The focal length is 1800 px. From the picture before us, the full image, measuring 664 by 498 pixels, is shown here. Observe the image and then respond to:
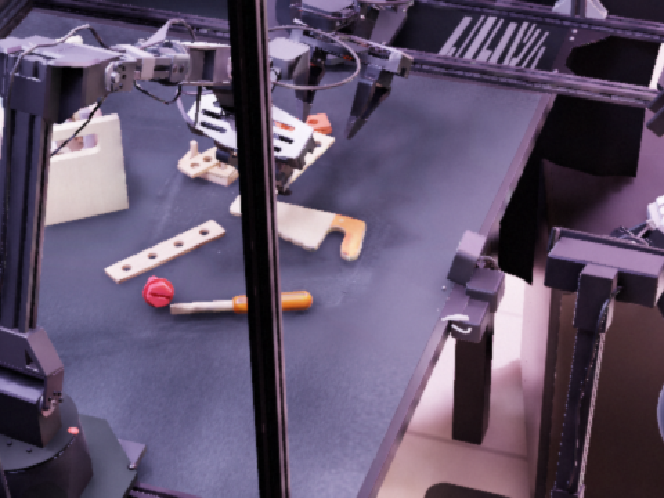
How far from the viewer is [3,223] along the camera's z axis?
62.94 inches

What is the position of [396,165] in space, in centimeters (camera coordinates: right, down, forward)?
(7.9, -10.3, 220.6)

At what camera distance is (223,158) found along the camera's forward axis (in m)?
2.024

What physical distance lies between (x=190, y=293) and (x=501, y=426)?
1055mm

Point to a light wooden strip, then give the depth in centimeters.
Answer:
(145, 263), 204.5 centimeters

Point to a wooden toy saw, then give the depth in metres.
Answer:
(305,233), 2.084 metres

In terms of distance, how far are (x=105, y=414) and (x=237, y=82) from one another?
74.8 centimetres

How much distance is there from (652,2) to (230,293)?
2.612 feet

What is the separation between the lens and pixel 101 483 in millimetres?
1731

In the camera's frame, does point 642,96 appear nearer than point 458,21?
Yes

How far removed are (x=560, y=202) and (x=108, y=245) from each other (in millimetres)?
767

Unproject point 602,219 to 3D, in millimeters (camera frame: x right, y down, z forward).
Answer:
(381, -42, 2540)

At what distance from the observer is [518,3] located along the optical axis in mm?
2481

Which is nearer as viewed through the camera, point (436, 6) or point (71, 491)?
point (71, 491)

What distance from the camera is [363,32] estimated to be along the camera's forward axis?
2.126m

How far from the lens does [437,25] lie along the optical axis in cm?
247.5

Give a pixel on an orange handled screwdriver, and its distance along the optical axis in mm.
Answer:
(235, 303), 1967 mm

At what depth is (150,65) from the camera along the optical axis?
171.6 centimetres

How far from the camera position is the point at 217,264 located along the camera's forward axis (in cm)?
205.1

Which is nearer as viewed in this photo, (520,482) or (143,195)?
(143,195)
